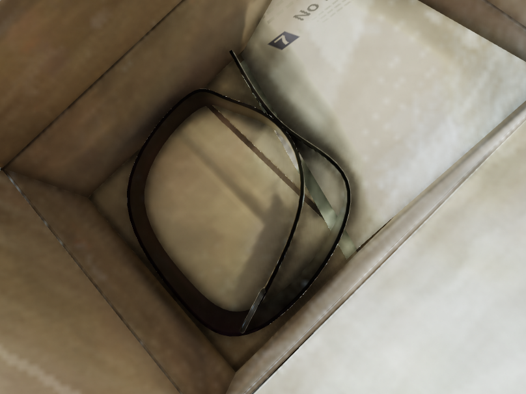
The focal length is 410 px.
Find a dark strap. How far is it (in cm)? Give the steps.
Position in the image: (138, 220)
Edge pixels: (158, 124), (309, 287)
Span in the image = sqrt((309 - 158)**2 + (287 - 124)**2) = 222 px
Real span ~ 19.7 cm
Distance from the camera = focal length * real span / span in the image = 410 * 19.7 / 222 = 36.4 cm
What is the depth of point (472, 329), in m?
0.213
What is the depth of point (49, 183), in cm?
33.9
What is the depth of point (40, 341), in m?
0.208
